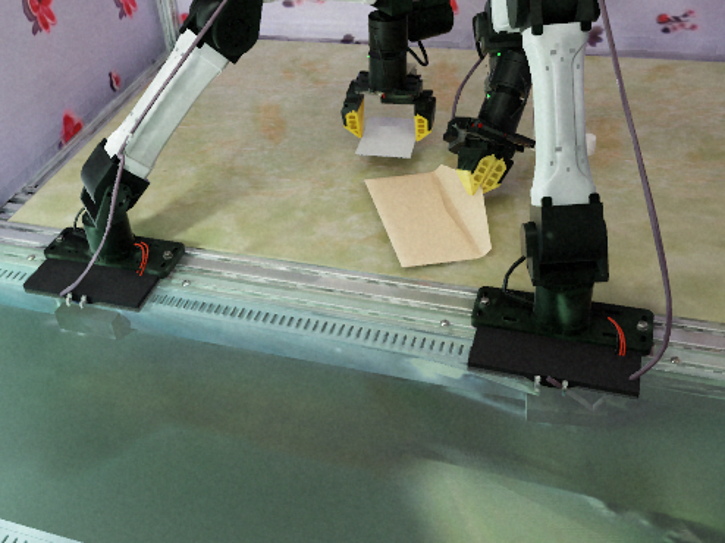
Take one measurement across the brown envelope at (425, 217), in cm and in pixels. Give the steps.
Actual span ≈ 13.8 cm
Opposite edges: (384, 226), (484, 206)
Span in the image = √((484 − 384)² + (226 − 206)²) = 102 px
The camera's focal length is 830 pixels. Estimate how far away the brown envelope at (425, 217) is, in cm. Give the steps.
Depth = focal length × actual span / span in the image = 830 × 13.8 / 102 = 112.3 cm
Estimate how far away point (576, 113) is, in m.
0.899
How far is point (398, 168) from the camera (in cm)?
130.1
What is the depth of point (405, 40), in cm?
120.9
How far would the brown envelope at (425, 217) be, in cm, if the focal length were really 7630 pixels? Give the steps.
Depth = focal length × actual span / span in the image = 7630 × 13.8 / 102 = 1032.3 cm
